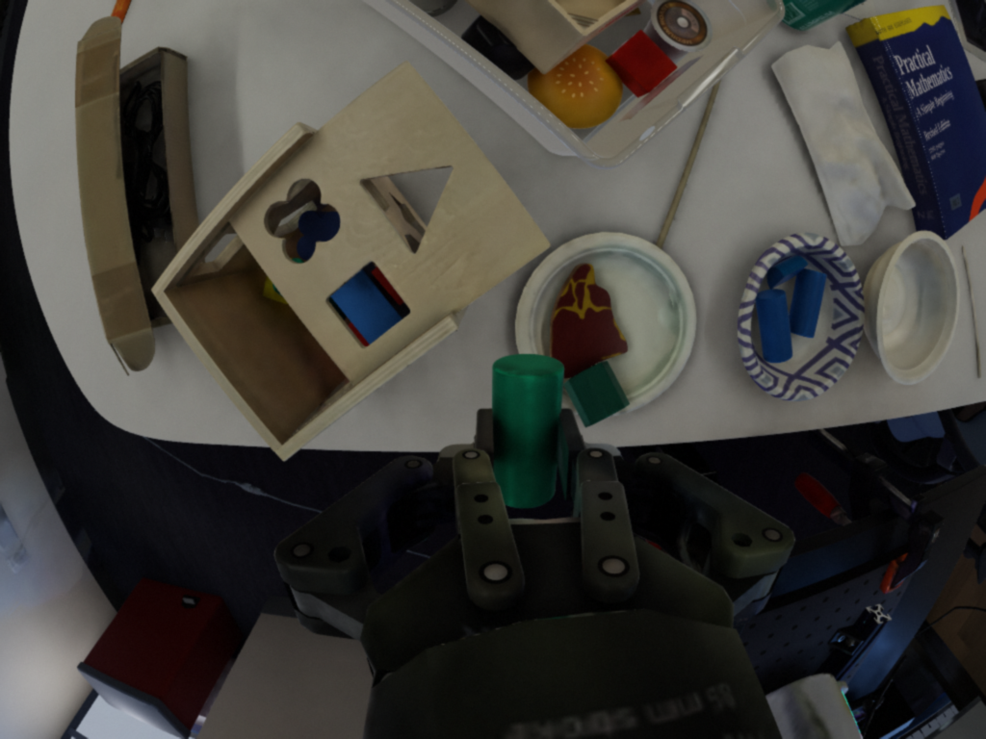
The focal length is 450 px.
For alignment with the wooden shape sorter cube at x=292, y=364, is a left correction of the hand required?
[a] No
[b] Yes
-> b
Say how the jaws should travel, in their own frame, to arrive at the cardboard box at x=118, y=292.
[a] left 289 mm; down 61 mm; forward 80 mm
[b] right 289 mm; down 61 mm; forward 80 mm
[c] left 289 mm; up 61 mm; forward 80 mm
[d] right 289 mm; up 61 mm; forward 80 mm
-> c
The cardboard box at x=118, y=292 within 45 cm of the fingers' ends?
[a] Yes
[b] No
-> a
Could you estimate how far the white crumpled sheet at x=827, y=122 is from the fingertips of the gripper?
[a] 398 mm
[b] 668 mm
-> a
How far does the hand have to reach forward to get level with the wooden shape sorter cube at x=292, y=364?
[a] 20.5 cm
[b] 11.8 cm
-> b
